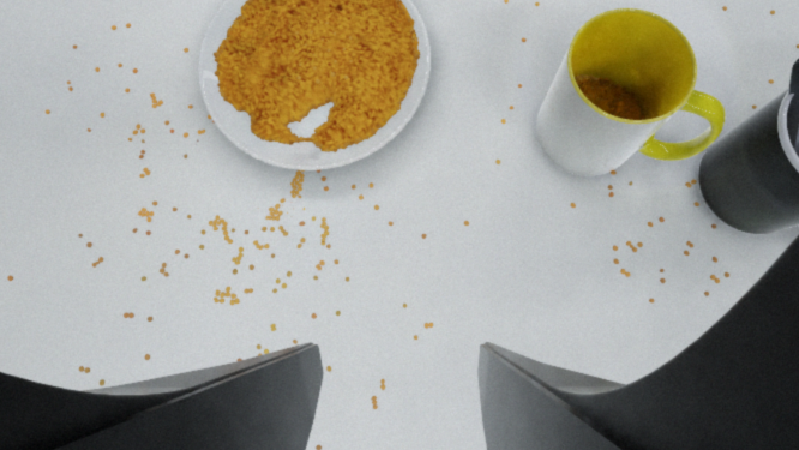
[request] Would you mind estimating how wide the white cup at pixel x=593, y=135 is? No need to be exact.
[reply] 10 cm wide.
